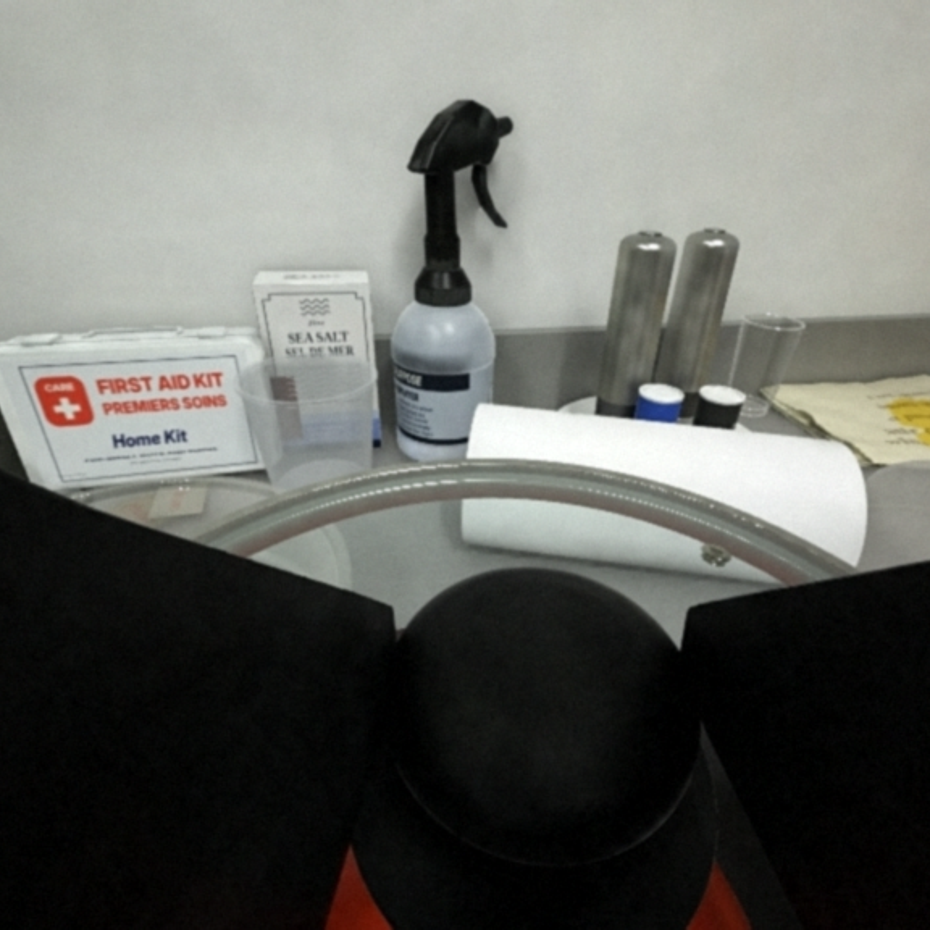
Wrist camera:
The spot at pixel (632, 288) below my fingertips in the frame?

no

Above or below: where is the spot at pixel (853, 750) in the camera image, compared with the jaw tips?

below

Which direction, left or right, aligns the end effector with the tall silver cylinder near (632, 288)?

right

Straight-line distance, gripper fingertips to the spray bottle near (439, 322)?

about 425 millimeters

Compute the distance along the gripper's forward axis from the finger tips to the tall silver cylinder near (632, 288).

about 433 millimeters

